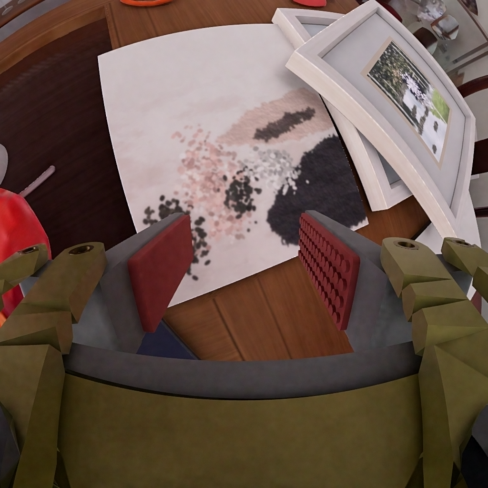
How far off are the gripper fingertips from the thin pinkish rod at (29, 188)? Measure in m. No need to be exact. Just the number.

0.26

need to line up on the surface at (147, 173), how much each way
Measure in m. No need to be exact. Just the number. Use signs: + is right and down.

(-0.08, -0.03)

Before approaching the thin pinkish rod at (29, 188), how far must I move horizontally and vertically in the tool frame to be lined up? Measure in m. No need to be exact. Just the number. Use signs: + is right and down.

(-0.24, -0.03)

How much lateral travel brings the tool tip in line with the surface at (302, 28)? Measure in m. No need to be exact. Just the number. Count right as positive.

+0.06

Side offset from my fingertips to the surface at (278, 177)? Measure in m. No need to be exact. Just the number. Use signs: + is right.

+0.03

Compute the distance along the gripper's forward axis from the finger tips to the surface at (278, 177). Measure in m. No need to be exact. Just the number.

0.10

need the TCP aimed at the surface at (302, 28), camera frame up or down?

up

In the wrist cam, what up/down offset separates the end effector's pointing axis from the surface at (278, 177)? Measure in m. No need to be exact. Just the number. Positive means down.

-0.02

